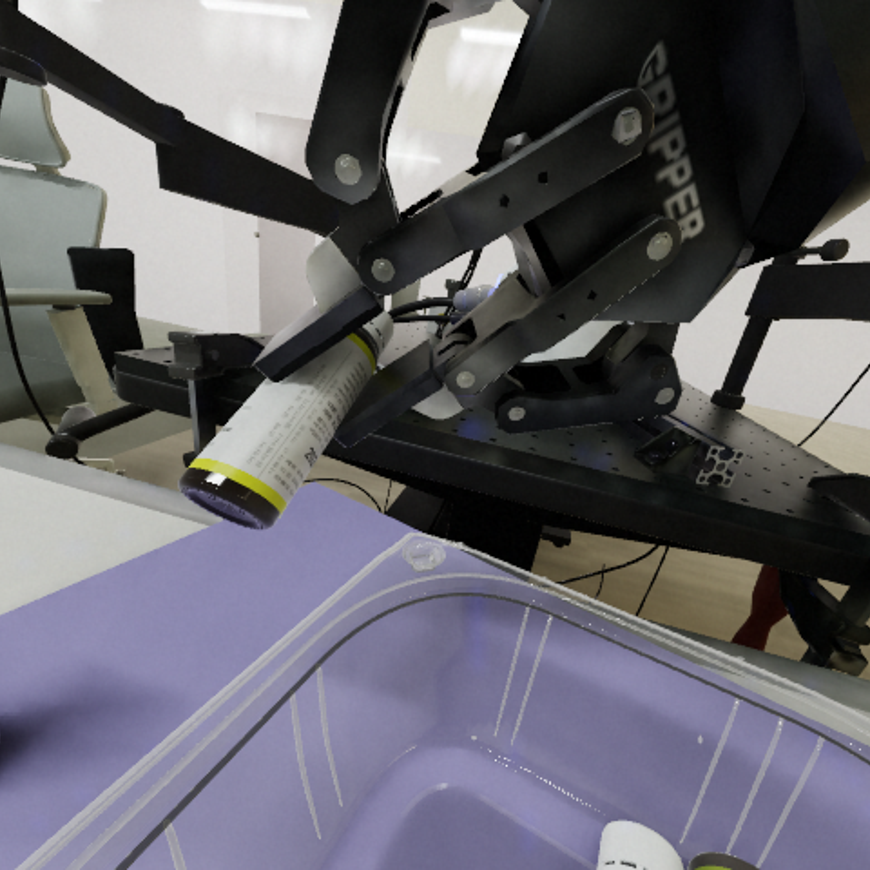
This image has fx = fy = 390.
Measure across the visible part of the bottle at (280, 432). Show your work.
True size ≈ 6.5 cm
Opposite edges: (215, 515), (362, 331)
Size in the image = sqrt((362 - 215)^2 + (515 - 331)^2) = 236 px
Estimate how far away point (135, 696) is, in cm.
13.2
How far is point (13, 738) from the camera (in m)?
0.116
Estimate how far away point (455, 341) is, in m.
0.116
